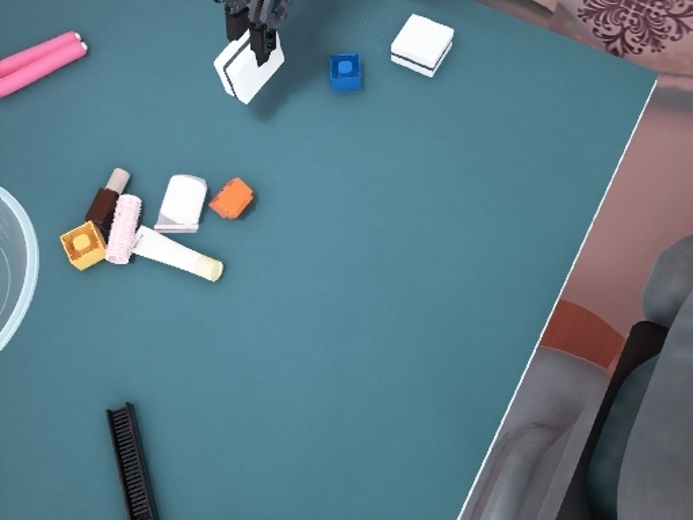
290mm — is the brown nail polish bottle at (x=102, y=210) closer than that to the camera? Answer yes or no. Answer: No
970mm — is the yellow building block at (x=90, y=251) closer than that to the camera? Answer yes or no. Answer: Yes
280mm — is the white sponge at (x=238, y=73) closer than that to the camera? Answer yes or no. Answer: No
970mm — is the white cream tube at (x=149, y=248) closer than that to the camera? Answer yes or no. Answer: Yes
1000mm — is the pink foam hair curler at (x=38, y=58) closer than that to the camera? Answer yes or no. Answer: Yes
